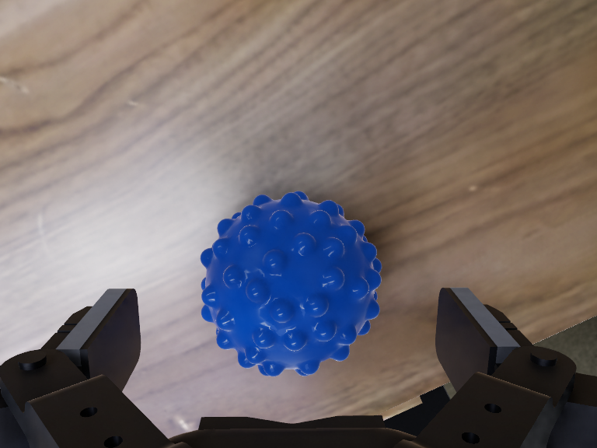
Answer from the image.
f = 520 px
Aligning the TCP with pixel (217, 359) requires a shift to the left.
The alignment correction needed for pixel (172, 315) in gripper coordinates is 4.8 cm to the left and 2.7 cm down.
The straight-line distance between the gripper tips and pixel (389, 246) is 6.8 cm.
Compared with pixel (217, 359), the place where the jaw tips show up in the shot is higher.
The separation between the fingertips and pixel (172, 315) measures 7.8 cm.
